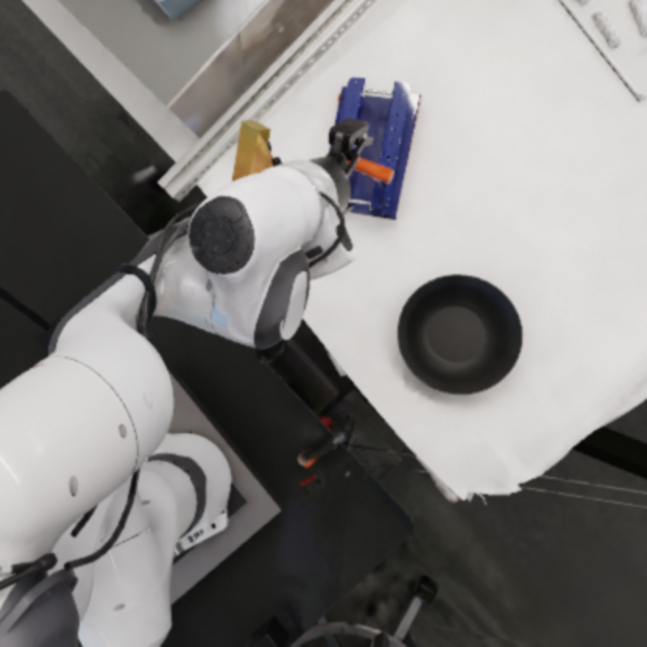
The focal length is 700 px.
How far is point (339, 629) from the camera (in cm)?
157.0
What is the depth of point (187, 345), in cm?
117.4
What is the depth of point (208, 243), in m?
0.640
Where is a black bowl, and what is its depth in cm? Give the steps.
Location: (463, 314)
Endpoints: (397, 334), (521, 334)
Span in the image = 521 - 397 = 124 px
True span: about 16.9 cm
Distance from the camera = focal length * true span / span in the image = 700 * 16.9 / 124 = 95.4 cm
